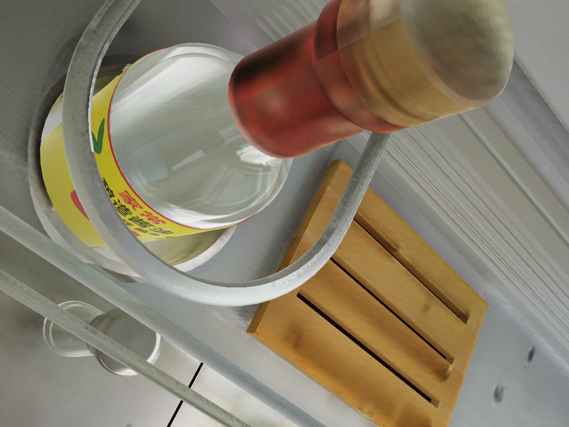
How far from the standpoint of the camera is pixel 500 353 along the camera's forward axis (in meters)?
0.337

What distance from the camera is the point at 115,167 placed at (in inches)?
6.84

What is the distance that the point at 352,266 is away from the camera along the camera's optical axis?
26.8cm

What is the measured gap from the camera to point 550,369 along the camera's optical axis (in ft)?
1.197

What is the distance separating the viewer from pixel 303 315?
249mm

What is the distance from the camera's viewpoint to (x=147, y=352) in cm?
54.4

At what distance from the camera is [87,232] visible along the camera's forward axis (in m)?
0.232

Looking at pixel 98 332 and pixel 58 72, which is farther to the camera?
pixel 98 332

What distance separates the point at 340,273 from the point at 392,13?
0.173 meters

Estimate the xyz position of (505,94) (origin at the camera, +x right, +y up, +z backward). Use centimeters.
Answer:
(7.4, 4.0, -19.9)

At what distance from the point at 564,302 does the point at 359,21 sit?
25.3 centimetres

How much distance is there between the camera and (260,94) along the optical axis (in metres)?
0.138

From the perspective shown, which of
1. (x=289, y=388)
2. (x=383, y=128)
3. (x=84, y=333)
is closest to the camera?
(x=383, y=128)

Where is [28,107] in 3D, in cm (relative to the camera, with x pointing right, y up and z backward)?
(-8.6, 3.6, -20.0)

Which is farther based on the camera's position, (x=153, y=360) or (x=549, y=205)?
(x=153, y=360)

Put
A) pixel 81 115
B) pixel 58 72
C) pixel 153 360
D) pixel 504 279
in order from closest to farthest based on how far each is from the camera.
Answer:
pixel 81 115 < pixel 58 72 < pixel 504 279 < pixel 153 360

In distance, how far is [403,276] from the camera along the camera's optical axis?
0.938 feet

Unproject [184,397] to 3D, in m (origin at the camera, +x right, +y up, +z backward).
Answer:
(-0.053, -0.098, -0.316)

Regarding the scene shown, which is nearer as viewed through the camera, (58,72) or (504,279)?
(58,72)

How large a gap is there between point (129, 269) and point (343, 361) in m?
0.105

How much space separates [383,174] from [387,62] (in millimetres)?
187

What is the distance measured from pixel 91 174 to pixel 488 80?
0.098 m
